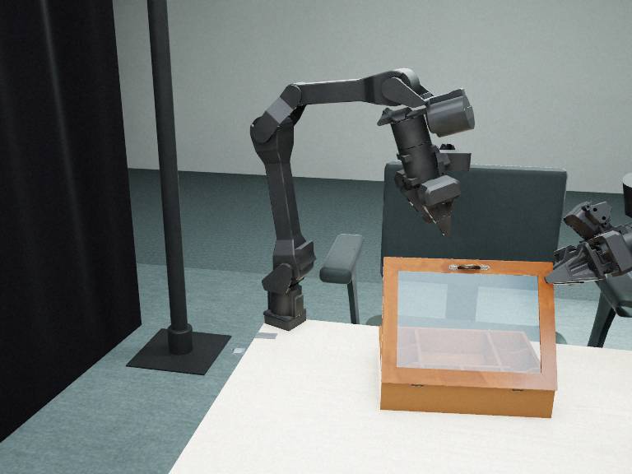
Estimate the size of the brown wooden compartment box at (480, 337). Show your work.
Actual span ≈ 26.6 cm
Edge pixels: (378, 334), (555, 340)
Span in the image = √((555 − 378)² + (340 − 334)²) = 177 px
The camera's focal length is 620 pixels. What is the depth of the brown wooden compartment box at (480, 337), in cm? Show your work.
Distance from the camera = focal length × actual span / span in the image = 620 × 26.6 / 177 = 93.2 cm
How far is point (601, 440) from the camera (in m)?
0.901
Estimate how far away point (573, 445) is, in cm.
88.9
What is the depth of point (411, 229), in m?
1.589
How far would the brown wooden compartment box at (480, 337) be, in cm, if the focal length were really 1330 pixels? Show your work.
Distance from the camera = focal length × actual span / span in the image = 1330 × 26.6 / 177 = 199.9 cm
